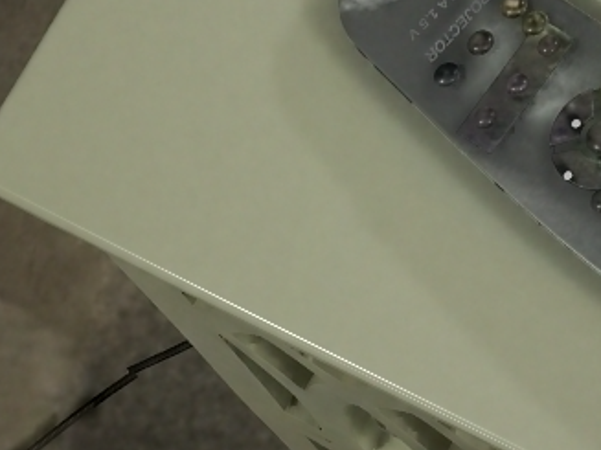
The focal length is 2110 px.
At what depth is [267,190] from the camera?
581mm

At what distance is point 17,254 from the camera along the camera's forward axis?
1.811 meters

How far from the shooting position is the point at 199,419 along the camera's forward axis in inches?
68.52

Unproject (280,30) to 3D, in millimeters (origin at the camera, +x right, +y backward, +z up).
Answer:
(-6, -595, 55)

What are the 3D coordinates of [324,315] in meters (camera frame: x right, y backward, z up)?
(0.006, -0.568, -0.024)

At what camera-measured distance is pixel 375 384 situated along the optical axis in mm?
562

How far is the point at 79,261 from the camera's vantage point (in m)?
1.799

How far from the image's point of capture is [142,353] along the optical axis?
69.51 inches

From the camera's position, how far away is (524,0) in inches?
22.12

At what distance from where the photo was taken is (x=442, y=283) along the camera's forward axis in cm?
56.5

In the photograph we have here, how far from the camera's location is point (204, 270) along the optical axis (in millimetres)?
578

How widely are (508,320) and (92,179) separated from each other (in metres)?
0.124

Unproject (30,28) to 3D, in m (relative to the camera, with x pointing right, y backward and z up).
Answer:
(-0.239, -1.871, 0.174)
